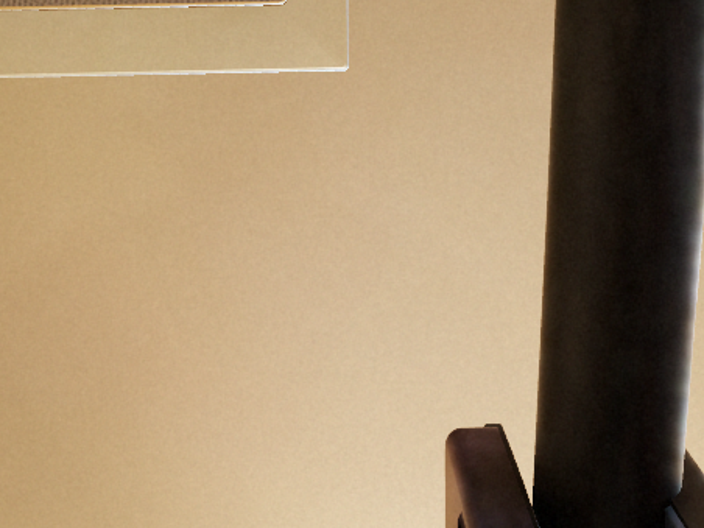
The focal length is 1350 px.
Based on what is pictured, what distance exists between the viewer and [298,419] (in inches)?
19.68

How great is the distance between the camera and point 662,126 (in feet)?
0.439

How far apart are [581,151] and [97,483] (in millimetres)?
394

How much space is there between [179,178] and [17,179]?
5.7cm

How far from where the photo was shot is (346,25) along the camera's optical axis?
1.517ft

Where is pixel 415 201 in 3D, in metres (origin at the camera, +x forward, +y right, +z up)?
(0.482, 0.022, 0.022)

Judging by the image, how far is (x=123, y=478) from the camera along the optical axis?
1.643 feet

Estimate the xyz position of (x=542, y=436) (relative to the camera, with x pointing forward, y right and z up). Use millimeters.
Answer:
(148, 21, -19)

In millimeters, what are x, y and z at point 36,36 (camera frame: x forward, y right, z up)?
(456, -107, 77)

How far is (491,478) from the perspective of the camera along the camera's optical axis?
153 mm

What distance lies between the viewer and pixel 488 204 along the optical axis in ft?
1.587

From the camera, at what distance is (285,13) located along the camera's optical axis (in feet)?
1.507

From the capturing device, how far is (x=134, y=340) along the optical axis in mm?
487

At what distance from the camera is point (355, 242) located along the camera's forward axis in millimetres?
484

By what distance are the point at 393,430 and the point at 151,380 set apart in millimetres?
92
